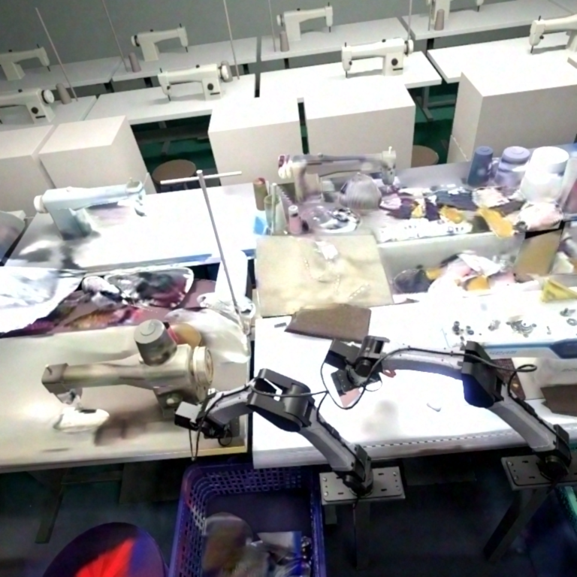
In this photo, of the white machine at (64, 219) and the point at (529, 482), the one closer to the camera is the point at (529, 482).
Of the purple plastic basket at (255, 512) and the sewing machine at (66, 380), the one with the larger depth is the purple plastic basket.
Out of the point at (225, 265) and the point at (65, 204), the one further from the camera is the point at (65, 204).
